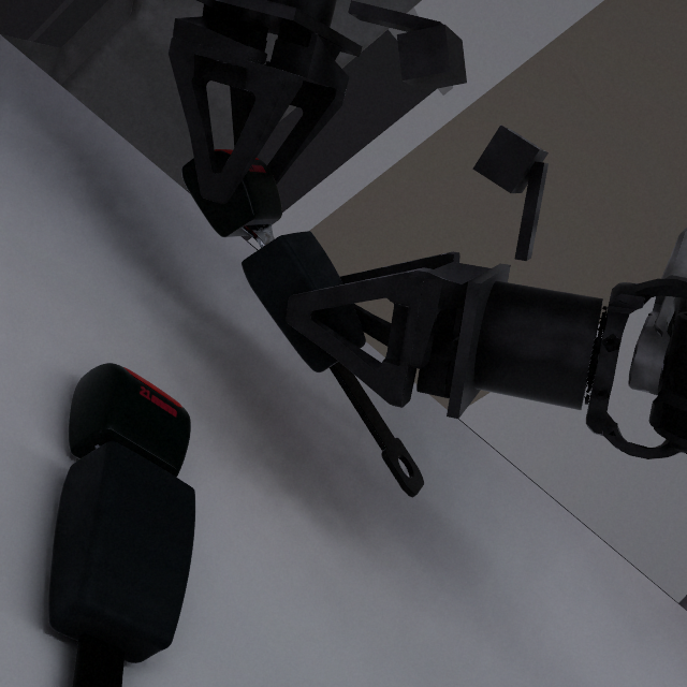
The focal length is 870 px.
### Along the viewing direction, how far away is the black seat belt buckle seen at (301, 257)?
Depth: 45.9 centimeters.

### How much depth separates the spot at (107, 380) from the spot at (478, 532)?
I'd say 32.0 centimeters.

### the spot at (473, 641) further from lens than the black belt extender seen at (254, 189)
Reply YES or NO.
YES.

